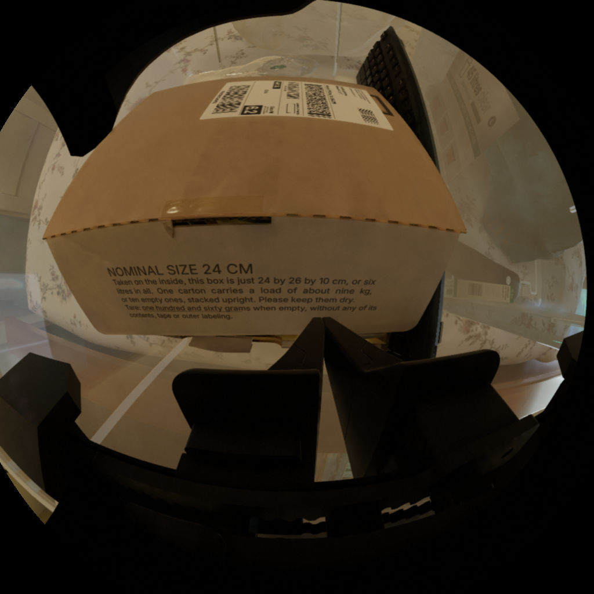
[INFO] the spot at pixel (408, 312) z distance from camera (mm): 157
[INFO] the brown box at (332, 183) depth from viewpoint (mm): 113
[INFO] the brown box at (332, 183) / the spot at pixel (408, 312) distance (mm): 105
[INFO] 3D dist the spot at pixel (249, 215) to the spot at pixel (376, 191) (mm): 69
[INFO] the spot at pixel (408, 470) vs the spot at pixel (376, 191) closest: spot at pixel (408, 470)
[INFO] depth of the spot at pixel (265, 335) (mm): 213
